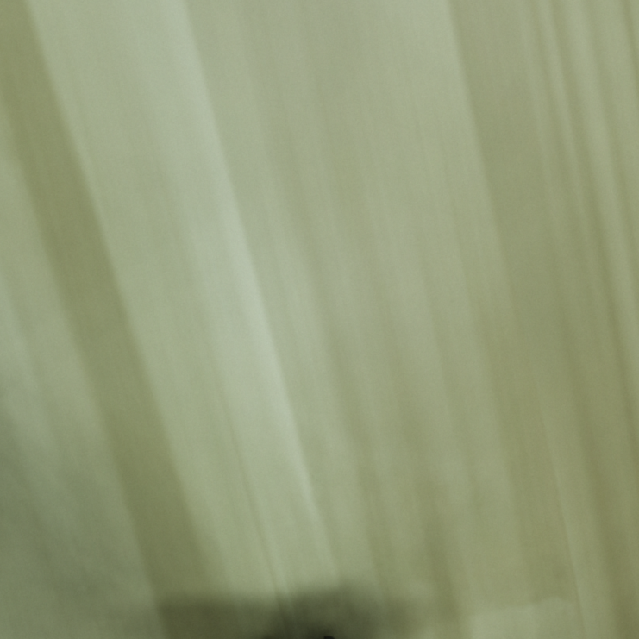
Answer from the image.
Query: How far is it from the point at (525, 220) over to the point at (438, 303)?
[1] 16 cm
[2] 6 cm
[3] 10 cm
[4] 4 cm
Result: [4]
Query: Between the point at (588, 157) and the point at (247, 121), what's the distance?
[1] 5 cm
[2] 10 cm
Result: [2]
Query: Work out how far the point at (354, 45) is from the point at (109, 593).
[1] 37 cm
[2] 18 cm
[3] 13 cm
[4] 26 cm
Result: [2]
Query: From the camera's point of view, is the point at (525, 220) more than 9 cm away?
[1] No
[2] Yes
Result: [2]
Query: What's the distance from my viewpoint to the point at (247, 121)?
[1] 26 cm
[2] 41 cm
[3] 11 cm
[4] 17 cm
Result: [3]
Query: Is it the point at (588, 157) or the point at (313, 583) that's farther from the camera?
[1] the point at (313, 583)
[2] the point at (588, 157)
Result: [2]
